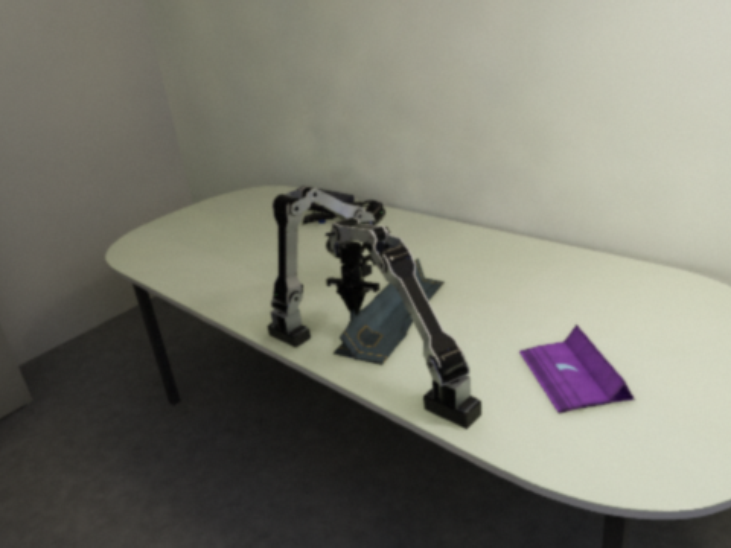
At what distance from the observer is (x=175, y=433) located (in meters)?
2.764

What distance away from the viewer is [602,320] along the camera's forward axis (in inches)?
72.99

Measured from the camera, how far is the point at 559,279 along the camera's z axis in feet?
6.821

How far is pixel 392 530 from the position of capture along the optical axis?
2.210 meters

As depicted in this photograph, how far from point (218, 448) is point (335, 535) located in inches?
27.07

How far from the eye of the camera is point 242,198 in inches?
120.62

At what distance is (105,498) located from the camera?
2.462 m

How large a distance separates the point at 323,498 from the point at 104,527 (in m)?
0.807

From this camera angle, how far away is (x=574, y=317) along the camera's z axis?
74.07 inches

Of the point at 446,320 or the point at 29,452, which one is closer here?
the point at 446,320

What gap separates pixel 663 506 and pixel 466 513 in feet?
3.472

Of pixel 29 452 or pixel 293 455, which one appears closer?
pixel 293 455

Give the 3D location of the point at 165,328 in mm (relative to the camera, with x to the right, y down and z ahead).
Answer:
(-1107, 299, 3561)

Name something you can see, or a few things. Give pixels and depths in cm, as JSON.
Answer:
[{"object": "folded trousers", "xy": [363, 337], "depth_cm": 186.9}, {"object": "purple cloth", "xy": [570, 378], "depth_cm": 162.2}]

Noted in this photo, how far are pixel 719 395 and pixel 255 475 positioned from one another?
163.6 centimetres

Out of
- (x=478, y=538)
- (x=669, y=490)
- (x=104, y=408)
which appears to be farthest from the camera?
(x=104, y=408)

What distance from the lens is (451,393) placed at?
1514mm

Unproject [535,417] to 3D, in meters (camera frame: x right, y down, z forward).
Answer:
(0.389, 0.331, 1.530)
